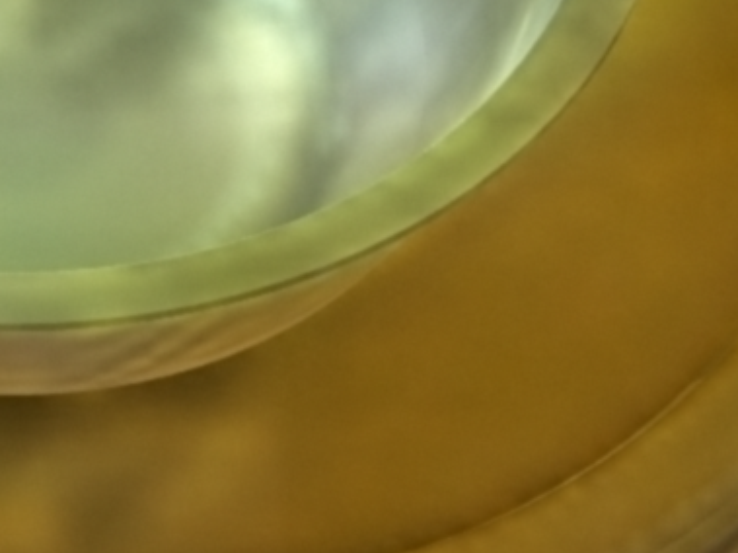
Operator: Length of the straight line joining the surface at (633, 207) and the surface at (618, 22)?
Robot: approximately 60 millimeters
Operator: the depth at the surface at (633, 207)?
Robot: approximately 575 millimeters
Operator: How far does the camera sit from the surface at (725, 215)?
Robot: approximately 575 millimeters
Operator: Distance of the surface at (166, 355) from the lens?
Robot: approximately 524 millimeters
